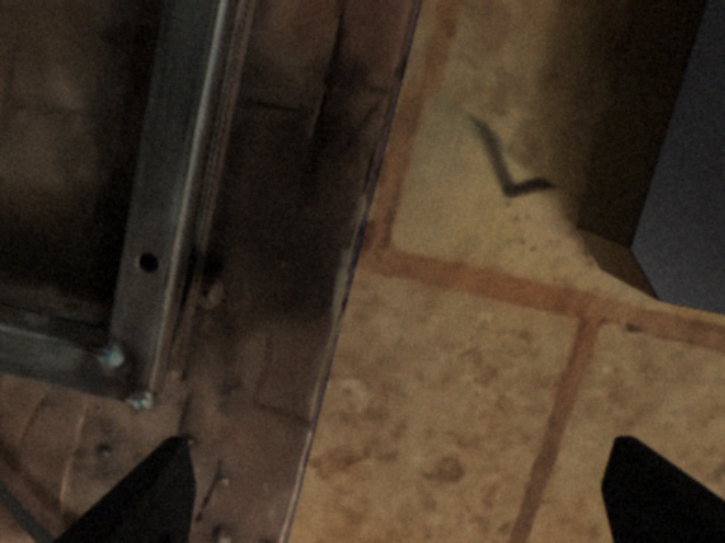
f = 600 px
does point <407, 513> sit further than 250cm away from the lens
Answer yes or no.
No

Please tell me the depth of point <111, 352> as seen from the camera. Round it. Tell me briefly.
Seen from the camera, point <111, 352> lies at a depth of 17cm.

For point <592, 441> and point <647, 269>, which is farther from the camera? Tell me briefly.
Of the pair point <592, 441> and point <647, 269>, the one farther out is point <592, 441>.

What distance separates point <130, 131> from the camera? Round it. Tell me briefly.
Seen from the camera, point <130, 131> lies at a depth of 20cm.

